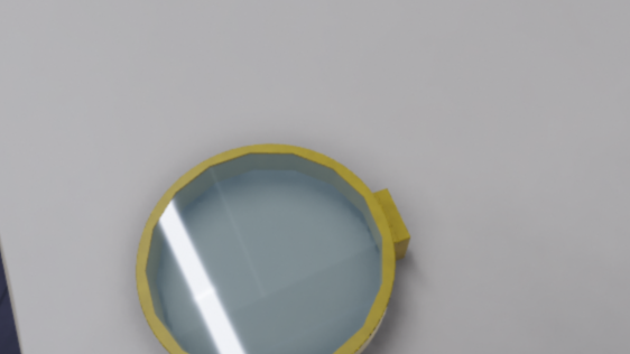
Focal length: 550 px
pixel 151,53 z-depth - 0.275 m
Distance (pixel 151,53, the glass near 246,226) - 0.120 m
pixel 161,1 / pixel 573,251 distance - 0.230 m
closest between pixel 80,201 and pixel 161,1 - Pixel 80,201
